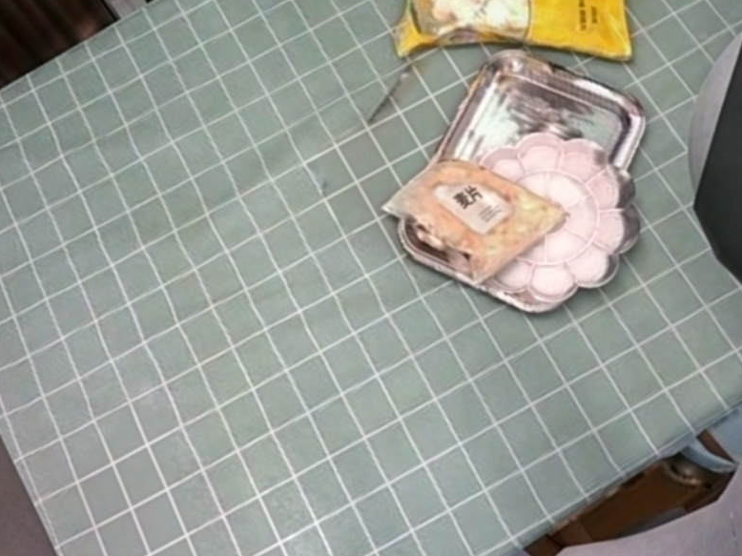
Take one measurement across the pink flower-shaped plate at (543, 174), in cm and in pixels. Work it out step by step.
Real span: about 16.9 cm
Opposite edges: (555, 134), (567, 298)
Apparent span = sqrt((567 - 555)^2 + (298 - 134)^2) = 164 px
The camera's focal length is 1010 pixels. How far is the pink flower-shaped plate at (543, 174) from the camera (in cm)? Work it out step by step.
Depth = focal length * real span / apparent span = 1010 * 16.9 / 164 = 104.1 cm
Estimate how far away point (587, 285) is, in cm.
94.3
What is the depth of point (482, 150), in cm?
104.1
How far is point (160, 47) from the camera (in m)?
1.139
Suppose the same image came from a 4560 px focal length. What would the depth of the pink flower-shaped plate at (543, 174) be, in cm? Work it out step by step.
Depth = focal length * real span / apparent span = 4560 * 16.9 / 164 = 469.9 cm
